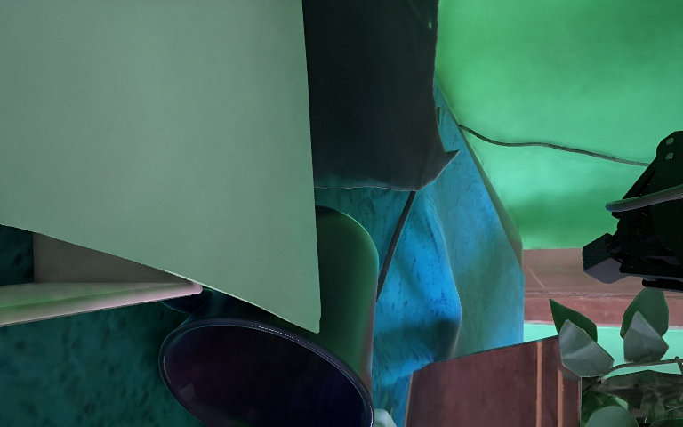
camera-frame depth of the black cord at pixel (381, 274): 0.42 m
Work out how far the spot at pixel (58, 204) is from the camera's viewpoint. 0.11 m
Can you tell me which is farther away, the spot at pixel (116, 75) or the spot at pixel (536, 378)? the spot at pixel (536, 378)
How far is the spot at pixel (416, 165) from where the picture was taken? 0.43 m
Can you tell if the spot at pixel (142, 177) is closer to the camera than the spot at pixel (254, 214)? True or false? true
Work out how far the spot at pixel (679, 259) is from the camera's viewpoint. 0.21 m
